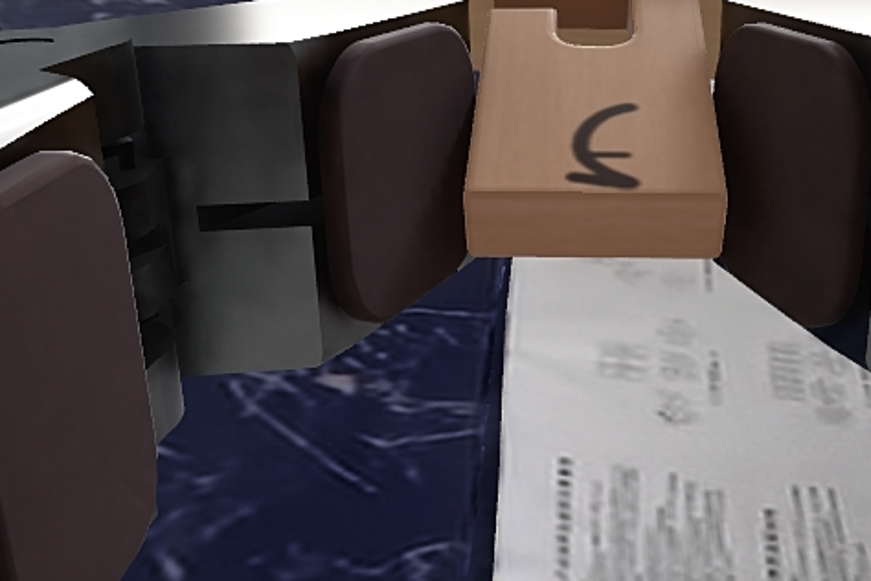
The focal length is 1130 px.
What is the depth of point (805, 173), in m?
0.116
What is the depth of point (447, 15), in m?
0.131
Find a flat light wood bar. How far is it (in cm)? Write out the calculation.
Pixel: (537, 168)
Edge pixels: (476, 106), (714, 108)
Size in the image = √((714 − 476)² + (108 − 106)²) = 238 px
Real size ≈ 2.8 cm
Depth = focal length × real size ÷ size in the image = 1130 × 2.8 ÷ 238 = 13.3 cm
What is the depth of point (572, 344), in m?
0.355
